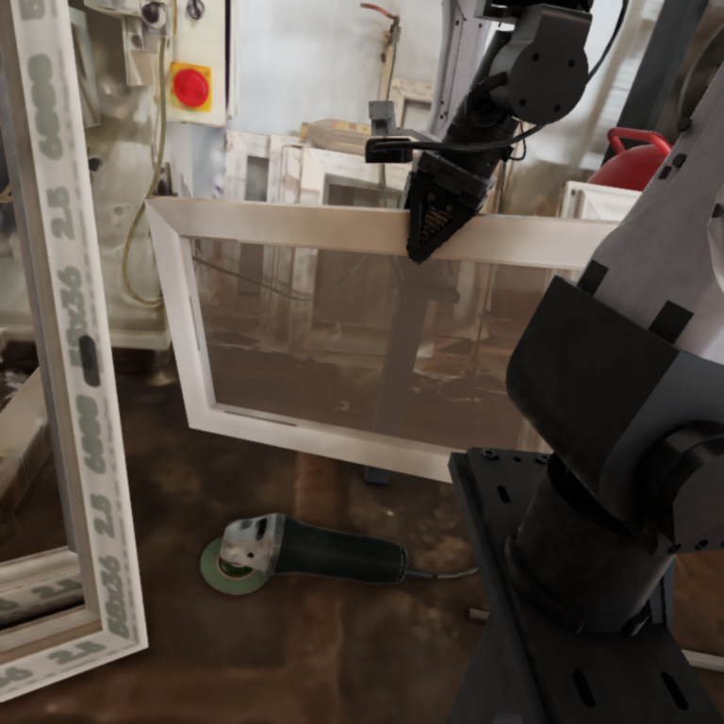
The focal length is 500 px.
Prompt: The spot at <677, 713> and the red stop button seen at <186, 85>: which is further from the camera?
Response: red stop button seen at <186, 85>

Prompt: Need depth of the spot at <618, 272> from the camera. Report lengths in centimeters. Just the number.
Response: 17.7

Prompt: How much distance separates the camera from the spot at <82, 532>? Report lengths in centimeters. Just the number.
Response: 55.2

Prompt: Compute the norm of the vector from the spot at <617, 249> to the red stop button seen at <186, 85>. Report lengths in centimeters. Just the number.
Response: 95.7

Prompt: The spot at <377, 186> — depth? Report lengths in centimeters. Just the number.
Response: 127.2

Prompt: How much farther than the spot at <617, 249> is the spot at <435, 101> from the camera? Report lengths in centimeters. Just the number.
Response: 44.3

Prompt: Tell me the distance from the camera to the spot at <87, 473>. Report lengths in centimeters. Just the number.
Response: 51.8

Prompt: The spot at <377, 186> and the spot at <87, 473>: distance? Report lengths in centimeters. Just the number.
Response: 99.8

